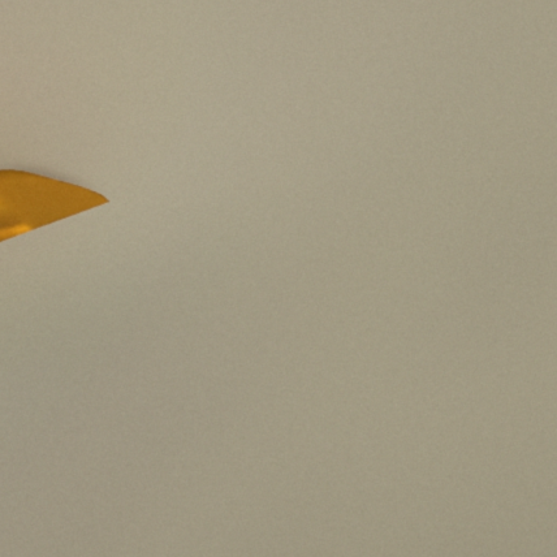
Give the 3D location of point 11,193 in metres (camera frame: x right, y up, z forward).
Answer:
(-0.171, 0.054, 0.961)

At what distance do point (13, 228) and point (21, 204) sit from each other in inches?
0.79

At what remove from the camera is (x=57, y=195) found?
3.240ft

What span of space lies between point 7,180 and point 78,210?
72 millimetres

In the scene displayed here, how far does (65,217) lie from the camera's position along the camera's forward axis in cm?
100.7

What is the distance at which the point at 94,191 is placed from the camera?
1006 millimetres

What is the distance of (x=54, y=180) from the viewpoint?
97.5cm

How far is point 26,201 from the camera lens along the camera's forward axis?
3.196 feet

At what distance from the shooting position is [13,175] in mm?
953

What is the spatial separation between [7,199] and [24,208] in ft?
0.059

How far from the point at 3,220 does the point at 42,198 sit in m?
0.029

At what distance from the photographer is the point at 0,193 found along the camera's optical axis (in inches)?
37.61

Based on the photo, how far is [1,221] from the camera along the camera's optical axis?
97.5 centimetres

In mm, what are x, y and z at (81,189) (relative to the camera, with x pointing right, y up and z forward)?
(-130, 59, 996)

